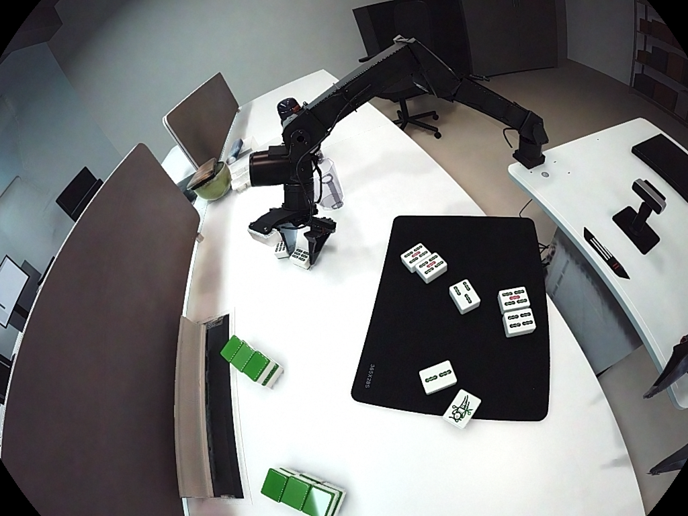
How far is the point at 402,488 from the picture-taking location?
264 mm

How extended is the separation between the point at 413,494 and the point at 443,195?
548mm

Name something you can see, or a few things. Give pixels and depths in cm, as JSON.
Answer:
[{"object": "green backed mahjong tile", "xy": [320, 503], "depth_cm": 24.4}, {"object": "white mahjong tile", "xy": [456, 414], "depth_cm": 28.4}]

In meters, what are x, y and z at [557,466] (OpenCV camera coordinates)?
(0.278, 0.272, 0.204)

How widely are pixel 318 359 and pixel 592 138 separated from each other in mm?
918

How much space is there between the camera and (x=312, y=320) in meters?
0.472

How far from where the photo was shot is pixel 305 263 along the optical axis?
1.742 ft

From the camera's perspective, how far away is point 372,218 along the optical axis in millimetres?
578

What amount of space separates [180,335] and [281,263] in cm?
27.1

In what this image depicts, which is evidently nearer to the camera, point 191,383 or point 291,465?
point 291,465

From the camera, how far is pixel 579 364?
0.272m

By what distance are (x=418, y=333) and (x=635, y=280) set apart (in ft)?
1.404

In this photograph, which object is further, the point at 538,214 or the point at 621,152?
the point at 538,214

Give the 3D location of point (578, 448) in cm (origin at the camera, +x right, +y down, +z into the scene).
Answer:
(31.3, 25.4, 20.4)

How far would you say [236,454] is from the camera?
0.352 meters

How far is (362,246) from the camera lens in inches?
21.24

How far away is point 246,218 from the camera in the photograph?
2.435 ft

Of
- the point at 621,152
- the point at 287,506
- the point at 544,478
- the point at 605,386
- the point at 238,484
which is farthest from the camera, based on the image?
the point at 605,386
